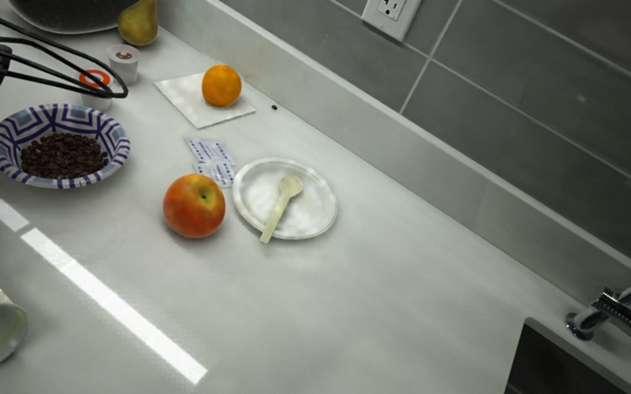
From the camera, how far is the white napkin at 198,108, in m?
Its depth is about 0.723 metres.
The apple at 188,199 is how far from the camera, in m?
The camera is 0.521 metres from the apple at 188,199.
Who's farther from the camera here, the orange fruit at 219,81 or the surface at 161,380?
Probably the orange fruit at 219,81.
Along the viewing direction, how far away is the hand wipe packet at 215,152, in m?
It's about 0.668 metres away.
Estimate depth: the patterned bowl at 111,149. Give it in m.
Around 0.594 metres.
